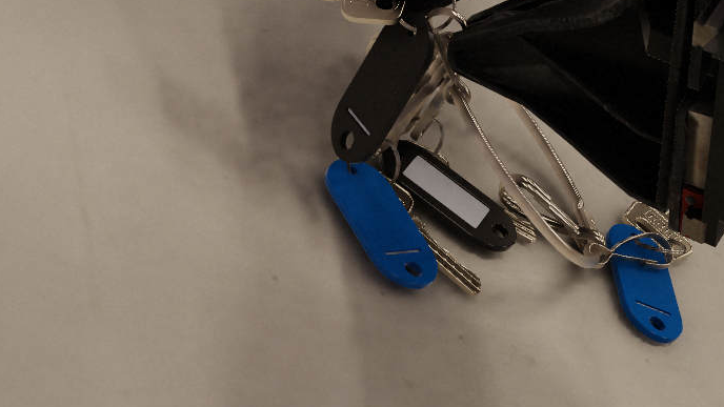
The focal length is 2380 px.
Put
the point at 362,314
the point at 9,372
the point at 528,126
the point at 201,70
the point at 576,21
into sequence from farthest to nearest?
the point at 528,126 > the point at 201,70 > the point at 362,314 > the point at 576,21 > the point at 9,372

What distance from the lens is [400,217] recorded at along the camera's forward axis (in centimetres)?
70.5

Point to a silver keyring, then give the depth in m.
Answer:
(508,181), 0.692 m

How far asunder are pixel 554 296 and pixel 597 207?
5.9cm

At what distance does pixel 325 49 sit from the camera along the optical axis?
2.503ft

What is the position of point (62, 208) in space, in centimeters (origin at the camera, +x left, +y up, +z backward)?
(8.1, -0.1, -64.0)

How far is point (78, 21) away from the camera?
70.7 centimetres

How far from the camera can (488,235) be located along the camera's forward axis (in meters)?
0.722

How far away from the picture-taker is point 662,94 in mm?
642

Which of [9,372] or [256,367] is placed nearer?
[9,372]

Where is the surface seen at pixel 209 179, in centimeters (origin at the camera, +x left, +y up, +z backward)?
(4.4, 0.7, -68.2)

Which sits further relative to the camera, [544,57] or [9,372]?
[544,57]

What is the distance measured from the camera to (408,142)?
2.412ft

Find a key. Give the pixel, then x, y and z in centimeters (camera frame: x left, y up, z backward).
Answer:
(465,207), at (-3.2, -0.1, -72.7)

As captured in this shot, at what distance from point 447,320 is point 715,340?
107mm

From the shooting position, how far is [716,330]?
2.480 ft

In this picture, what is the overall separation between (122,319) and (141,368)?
0.056 ft

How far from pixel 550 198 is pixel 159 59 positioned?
130 mm

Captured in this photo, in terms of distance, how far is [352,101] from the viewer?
27.19 inches
